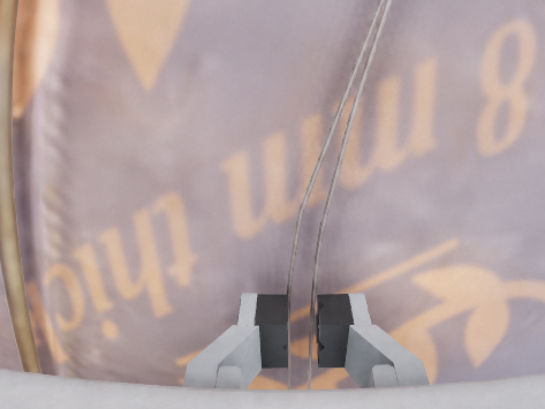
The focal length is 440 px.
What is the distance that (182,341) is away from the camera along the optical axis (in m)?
0.16

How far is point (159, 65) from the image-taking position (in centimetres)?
11.9

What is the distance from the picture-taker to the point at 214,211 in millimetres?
137

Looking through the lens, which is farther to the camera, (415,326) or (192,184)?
(415,326)

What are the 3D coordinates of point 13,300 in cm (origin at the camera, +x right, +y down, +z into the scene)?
(-9.3, 3.2, 13.7)

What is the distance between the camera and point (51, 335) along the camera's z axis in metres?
0.16

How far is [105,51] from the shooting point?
0.383 ft

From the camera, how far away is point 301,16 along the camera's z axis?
4.43 inches

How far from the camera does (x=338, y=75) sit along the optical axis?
11.9 centimetres

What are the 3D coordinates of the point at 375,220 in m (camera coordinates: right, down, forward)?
(0.032, 0.005, 0.137)

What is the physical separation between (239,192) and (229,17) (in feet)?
0.17

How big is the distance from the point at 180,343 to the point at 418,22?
0.14m

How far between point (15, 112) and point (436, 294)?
0.16 m

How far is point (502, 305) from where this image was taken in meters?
0.15

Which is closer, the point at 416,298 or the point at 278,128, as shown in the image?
the point at 278,128

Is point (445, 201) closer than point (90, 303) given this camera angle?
Yes

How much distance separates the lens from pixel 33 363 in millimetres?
153

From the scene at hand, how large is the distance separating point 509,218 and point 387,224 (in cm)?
4.4

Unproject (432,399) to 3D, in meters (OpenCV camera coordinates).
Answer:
(0.034, 0.041, 0.082)

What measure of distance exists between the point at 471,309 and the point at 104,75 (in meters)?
0.15

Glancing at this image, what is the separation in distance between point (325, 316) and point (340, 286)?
0.03 metres
